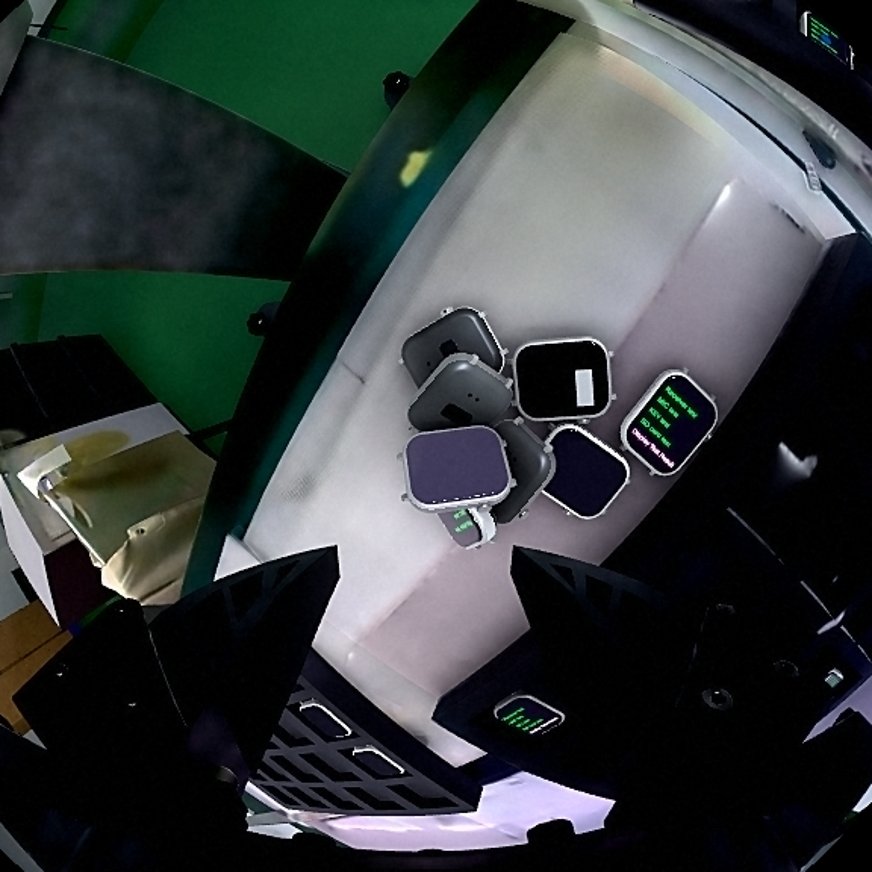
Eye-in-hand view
**Question:** is the dark-screened watch at (x=574, y=477) more right than the gripper fingers
(Y/N)
**Answer:** Y

**Question:** is the surface at (x=791, y=474) more right than the gripper fingers
(Y/N)
**Answer:** Y

**Question:** is the surface at (x=368, y=317) more right than the gripper fingers
(Y/N)
**Answer:** N

**Question:** is the surface at (x=533, y=450) more right than the gripper fingers
(Y/N)
**Answer:** Y

